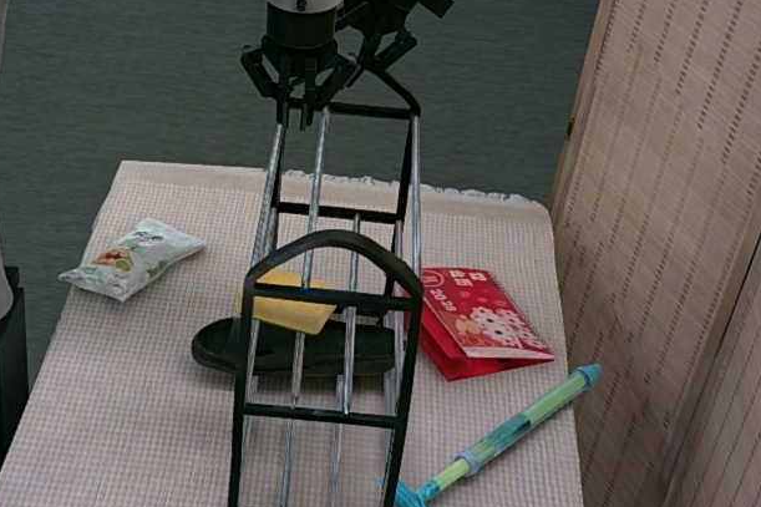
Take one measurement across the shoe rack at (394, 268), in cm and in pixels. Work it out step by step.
Physical size ≈ 18.4 cm
Edges: (243, 292), (422, 307)
Size in the image = √((422 − 243)² + (307 − 292)²) = 180 px
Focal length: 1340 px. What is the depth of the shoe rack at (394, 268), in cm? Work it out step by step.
Depth = focal length × physical size / size in the image = 1340 × 18.4 / 180 = 137.0 cm
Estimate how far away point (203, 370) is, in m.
1.783
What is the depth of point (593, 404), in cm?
215.6
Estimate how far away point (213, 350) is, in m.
1.762
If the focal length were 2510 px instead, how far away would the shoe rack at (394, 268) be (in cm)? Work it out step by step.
Depth = focal length × physical size / size in the image = 2510 × 18.4 / 180 = 256.6 cm
